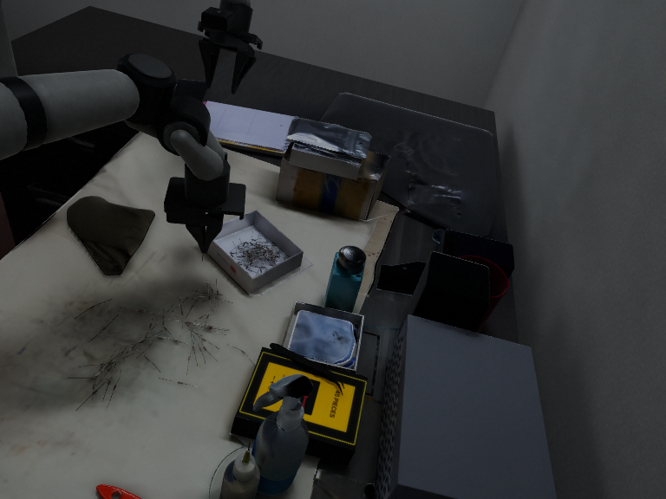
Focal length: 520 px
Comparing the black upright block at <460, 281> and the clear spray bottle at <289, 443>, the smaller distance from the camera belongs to the clear spray bottle.
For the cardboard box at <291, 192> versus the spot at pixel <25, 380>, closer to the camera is the spot at pixel <25, 380>.
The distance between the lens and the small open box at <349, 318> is 768 mm.
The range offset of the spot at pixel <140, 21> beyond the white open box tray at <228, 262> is 723 mm.
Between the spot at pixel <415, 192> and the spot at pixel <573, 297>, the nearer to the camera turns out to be the spot at pixel <573, 297>.
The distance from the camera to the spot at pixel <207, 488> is 574 mm.
